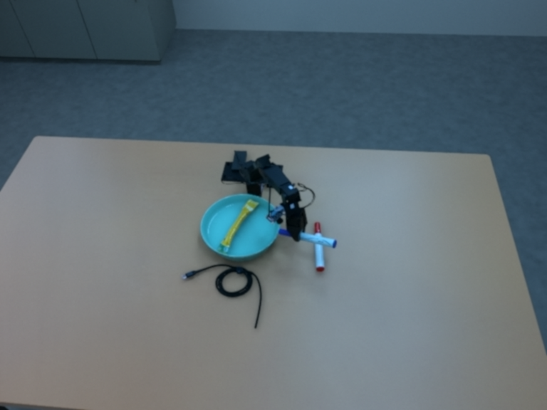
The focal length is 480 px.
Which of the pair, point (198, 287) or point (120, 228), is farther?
point (120, 228)

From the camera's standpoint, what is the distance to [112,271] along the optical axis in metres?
1.10

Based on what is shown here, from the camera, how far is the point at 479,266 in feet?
3.54

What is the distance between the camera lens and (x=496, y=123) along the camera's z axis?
8.304 ft

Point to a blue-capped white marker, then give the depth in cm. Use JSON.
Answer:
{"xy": [315, 239], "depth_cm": 103.6}

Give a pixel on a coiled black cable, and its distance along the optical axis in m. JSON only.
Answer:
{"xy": [223, 292], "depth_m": 1.049}

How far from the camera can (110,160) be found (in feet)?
4.41

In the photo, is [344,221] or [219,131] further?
[219,131]

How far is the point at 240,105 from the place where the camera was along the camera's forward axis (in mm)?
2698

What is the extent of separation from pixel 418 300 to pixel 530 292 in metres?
1.10

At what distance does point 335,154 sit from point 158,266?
0.56 meters

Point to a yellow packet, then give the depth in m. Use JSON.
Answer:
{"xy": [223, 249], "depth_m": 1.085}

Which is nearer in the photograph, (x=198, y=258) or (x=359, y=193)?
(x=198, y=258)

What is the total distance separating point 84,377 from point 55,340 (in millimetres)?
113

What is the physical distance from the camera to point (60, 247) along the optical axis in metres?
1.15

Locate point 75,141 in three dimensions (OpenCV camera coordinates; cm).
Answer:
(-57.5, -18.6, 140.1)

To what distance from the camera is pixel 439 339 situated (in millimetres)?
969

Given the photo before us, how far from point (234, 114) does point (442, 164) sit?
1.56 meters

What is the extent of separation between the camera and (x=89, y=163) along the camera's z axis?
1338 millimetres

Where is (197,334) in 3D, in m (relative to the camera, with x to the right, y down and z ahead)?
(-0.156, 0.268, 0.992)
